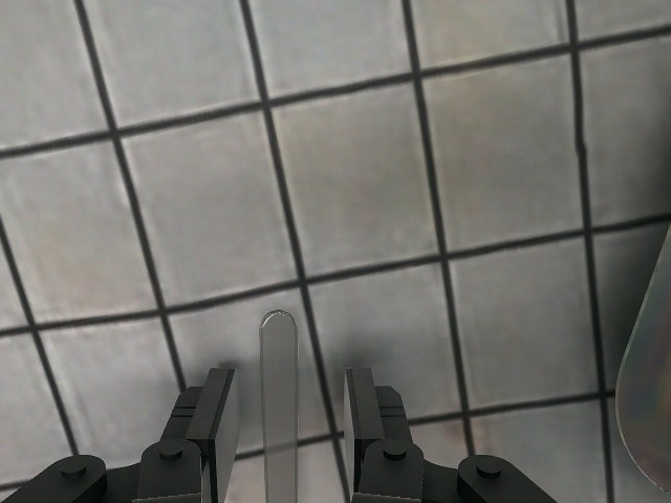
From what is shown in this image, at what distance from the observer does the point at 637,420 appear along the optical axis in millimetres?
185

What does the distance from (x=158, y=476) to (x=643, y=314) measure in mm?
120

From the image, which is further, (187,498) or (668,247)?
(668,247)

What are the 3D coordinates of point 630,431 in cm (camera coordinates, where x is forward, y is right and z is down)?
(18.6, 7.6, 4.6)

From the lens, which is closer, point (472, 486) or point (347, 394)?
point (472, 486)

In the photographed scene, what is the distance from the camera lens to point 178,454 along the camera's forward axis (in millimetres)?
145

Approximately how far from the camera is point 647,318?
17.7 cm

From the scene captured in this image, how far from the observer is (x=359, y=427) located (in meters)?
0.16

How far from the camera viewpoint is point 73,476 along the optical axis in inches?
5.43

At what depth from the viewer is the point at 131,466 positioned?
15.1cm

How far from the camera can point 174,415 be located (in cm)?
17.1

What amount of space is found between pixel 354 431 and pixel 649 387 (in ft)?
0.26

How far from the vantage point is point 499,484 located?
139mm

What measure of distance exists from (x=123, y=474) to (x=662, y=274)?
0.434 ft

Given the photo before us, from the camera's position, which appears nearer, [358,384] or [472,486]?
[472,486]

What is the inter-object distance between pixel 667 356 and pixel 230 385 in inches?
4.28

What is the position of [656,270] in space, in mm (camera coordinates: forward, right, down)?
(174, 77, 5)

